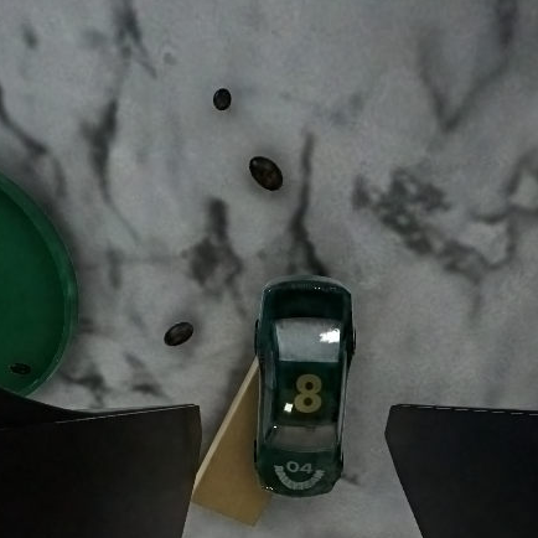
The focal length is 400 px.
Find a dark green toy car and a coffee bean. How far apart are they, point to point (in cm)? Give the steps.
Dark green toy car: at (306, 316), depth ≈ 10.6 cm
Coffee bean: at (265, 179), depth ≈ 11.7 cm
Difference in the image plane ≈ 4.2 cm
Depth difference = 11.7 − 10.6 = 1.1 cm
Straight-line distance = √(difference in the image plane² + depth difference²) = √(4.2² + 1.1²) = 4.3 cm
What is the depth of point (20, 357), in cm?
14.0
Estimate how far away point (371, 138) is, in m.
0.12
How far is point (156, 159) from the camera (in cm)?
12.2
